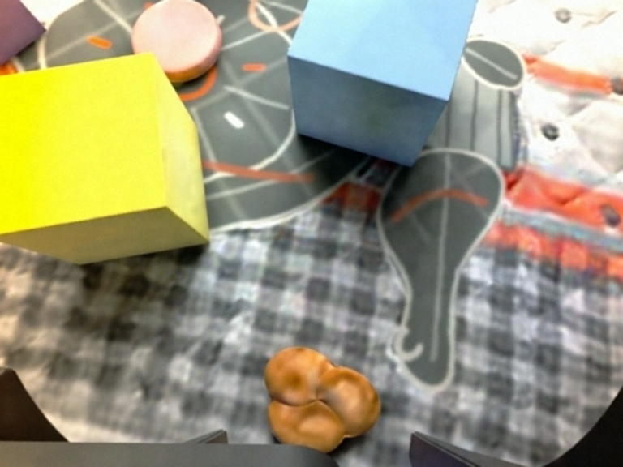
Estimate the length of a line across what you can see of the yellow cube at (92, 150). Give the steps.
Actual size ≈ 7.9 cm
Opposite edges: (79, 64), (110, 259)
Size in pixels = √((110 - 79)² + (259 - 64)²) = 197 px
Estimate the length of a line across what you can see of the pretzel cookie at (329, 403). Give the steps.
Actual size ≈ 4.6 cm
Opposite edges: (267, 390), (379, 414)
Size in pixels = √((379 - 267)² + (414 - 390)²) = 115 px
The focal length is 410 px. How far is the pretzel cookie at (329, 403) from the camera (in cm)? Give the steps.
Depth = focal length × actual size / size in pixels = 410 × 4.6 / 115 = 16.4 cm
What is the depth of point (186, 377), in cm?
18.0
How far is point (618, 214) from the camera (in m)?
0.19
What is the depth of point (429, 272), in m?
0.19
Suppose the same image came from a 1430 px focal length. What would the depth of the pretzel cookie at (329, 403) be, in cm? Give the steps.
Depth = focal length × actual size / size in pixels = 1430 × 4.6 / 115 = 57.2 cm
